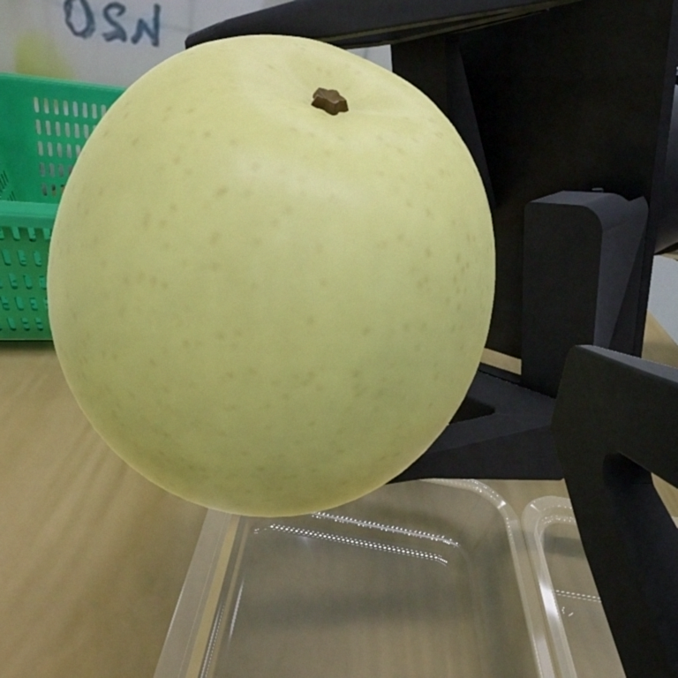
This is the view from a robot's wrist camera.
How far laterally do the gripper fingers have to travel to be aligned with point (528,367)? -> right 2.5 inches
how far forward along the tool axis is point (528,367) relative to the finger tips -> 2.5 inches
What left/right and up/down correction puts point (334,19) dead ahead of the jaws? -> right 0.5 inches, then up 1.8 inches
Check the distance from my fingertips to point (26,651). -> 7.8 inches
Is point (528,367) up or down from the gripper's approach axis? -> down
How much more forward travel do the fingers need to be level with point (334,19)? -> 1.5 inches
